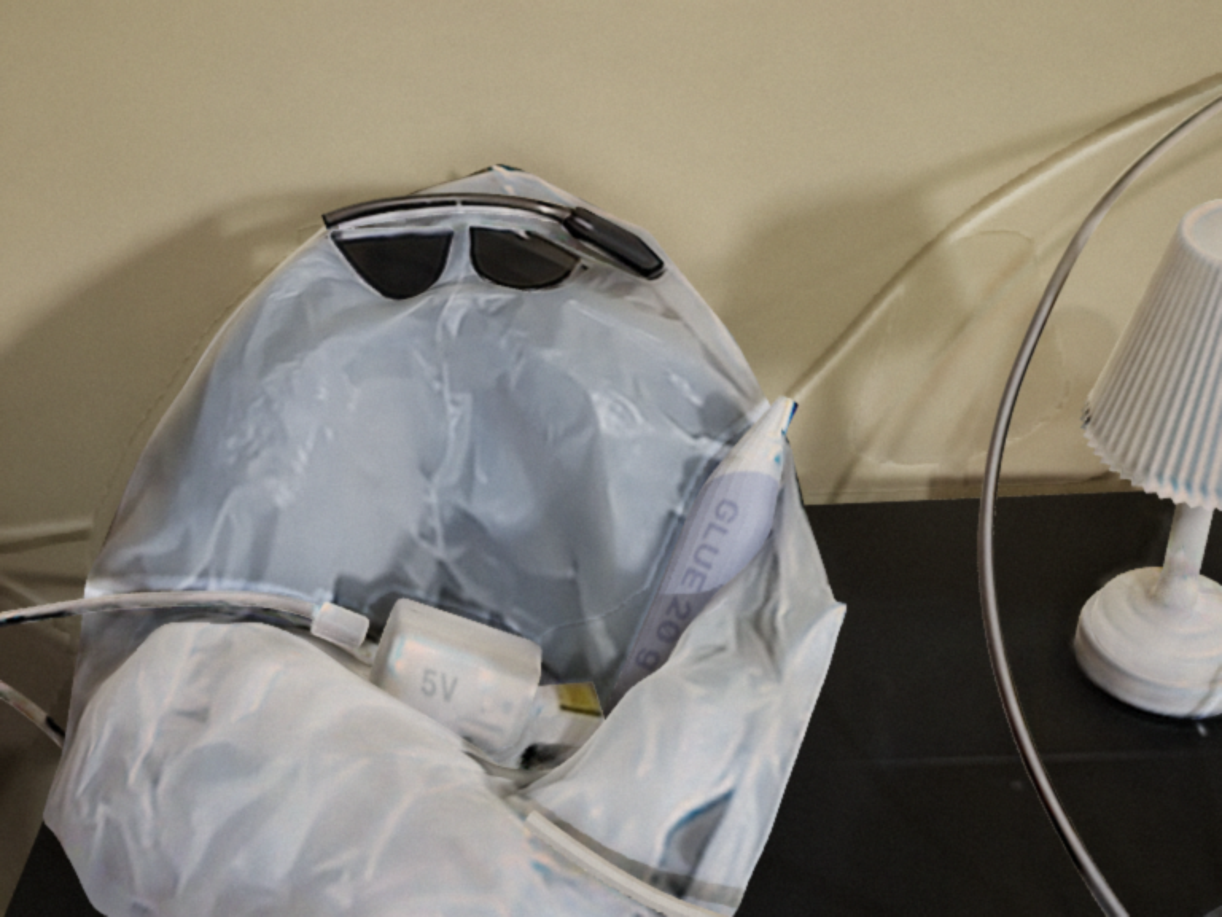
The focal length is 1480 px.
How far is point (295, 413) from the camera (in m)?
0.370
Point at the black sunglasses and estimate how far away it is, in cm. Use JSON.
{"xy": [416, 269], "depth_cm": 40.6}
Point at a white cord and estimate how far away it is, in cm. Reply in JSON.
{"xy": [629, 885], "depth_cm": 29.0}
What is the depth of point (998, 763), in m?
0.390
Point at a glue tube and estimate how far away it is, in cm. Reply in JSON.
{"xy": [707, 529], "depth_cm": 38.0}
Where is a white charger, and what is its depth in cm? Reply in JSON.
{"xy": [490, 712], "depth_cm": 36.3}
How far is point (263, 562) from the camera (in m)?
0.378
